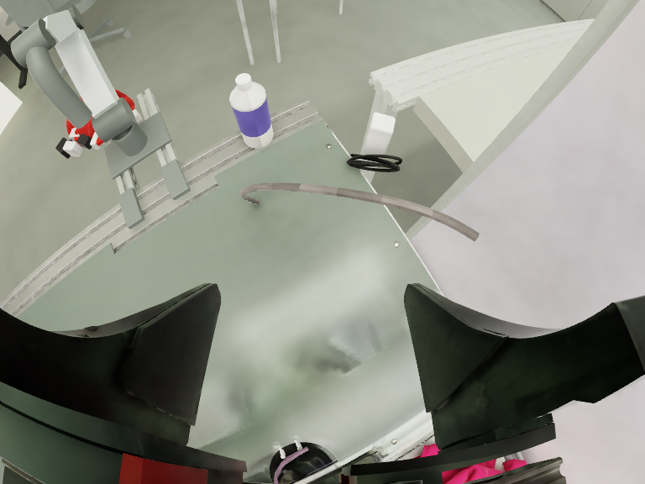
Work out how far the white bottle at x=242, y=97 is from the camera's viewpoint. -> About 36.5 cm.
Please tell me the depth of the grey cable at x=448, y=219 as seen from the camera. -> About 19.7 cm.
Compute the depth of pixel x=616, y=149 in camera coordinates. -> About 10.8 cm.
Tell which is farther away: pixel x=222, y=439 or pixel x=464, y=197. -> Pixel x=222, y=439.
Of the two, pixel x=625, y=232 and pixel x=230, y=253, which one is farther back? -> Pixel x=230, y=253.
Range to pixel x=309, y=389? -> About 38.9 cm.
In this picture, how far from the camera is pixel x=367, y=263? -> About 43.3 cm.
